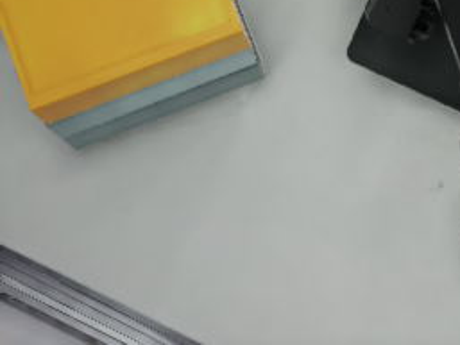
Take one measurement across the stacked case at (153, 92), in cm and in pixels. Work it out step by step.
True span ≈ 23.7 cm
Opposite edges: (54, 132), (254, 52)
Span in pixels = √((254 - 54)² + (132 - 52)²) = 215 px
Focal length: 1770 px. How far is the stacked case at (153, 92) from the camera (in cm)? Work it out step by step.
Depth = focal length × true span / span in pixels = 1770 × 23.7 / 215 = 195.1 cm
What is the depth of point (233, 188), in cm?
205.8
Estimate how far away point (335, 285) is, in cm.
203.5
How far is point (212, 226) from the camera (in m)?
2.049
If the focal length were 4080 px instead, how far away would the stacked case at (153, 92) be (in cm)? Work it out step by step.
Depth = focal length × true span / span in pixels = 4080 × 23.7 / 215 = 449.7 cm
